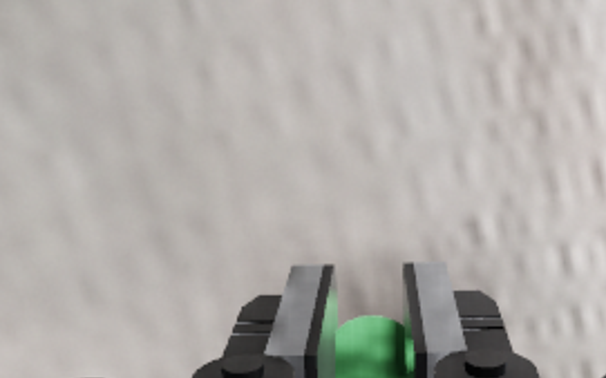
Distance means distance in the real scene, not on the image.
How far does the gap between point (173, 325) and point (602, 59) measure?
0.087m

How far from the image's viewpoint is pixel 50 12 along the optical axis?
0.540ft

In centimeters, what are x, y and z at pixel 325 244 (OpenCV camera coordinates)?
(0.4, 1.0, 17.2)

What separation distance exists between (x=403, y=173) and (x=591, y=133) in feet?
0.107

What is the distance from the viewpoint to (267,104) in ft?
0.546

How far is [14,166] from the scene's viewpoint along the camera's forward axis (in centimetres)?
17.2

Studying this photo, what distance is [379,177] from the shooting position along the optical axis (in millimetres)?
168

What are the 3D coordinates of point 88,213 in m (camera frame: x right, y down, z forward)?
(-0.037, 0.004, 0.173)

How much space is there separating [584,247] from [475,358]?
0.210ft

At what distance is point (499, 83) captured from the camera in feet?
0.535

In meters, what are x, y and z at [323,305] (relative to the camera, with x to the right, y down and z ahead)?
(0.003, 0.016, 0.138)

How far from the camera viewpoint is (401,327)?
0.156m

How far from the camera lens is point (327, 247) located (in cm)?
17.2

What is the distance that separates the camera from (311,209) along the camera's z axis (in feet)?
0.559

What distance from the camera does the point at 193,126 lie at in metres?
0.168
